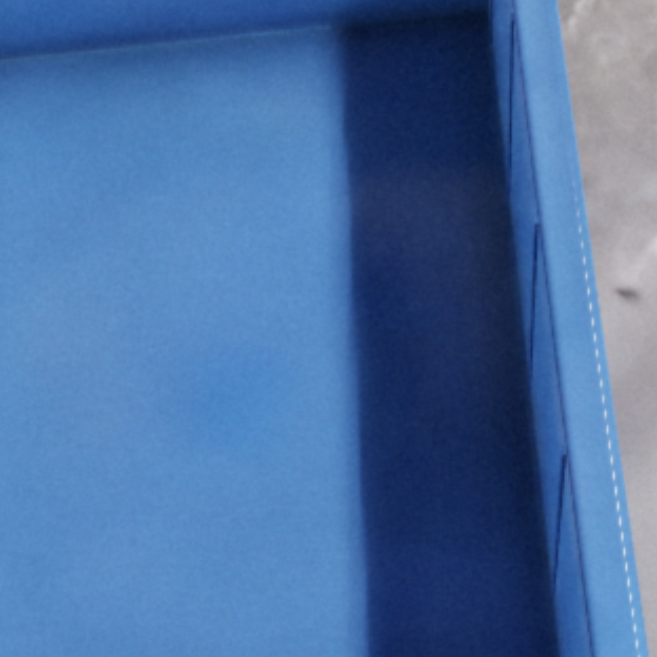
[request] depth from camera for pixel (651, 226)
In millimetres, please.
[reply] 352mm
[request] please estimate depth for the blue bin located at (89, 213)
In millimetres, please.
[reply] 362mm
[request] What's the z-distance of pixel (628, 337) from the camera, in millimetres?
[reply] 340mm
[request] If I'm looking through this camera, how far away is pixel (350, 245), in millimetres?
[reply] 351mm
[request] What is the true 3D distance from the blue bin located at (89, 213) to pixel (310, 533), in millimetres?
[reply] 85mm
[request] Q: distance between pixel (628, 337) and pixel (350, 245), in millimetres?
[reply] 55mm
